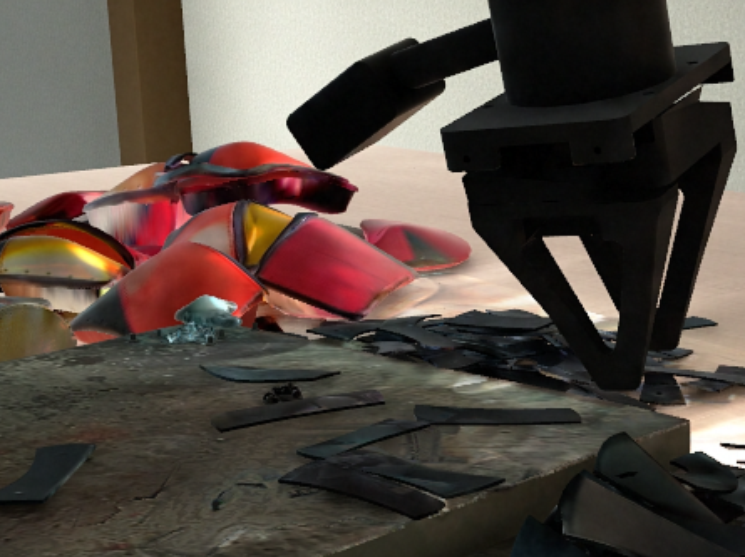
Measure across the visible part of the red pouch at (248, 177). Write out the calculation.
Real size: about 10.8 cm
Endpoints: (157, 178), (341, 176)
Size in pixels = sqrt((341 - 157)^2 + (178 - 176)^2) = 184 px
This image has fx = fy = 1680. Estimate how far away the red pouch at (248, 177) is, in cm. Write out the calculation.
Distance = focal length * real size / size in pixels = 1680 * 10.8 / 184 = 98.6 cm
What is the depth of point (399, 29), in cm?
235.2
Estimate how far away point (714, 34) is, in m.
1.91
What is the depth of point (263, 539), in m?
0.47
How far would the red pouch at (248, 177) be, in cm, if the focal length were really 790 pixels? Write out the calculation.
Distance = focal length * real size / size in pixels = 790 * 10.8 / 184 = 46.4 cm
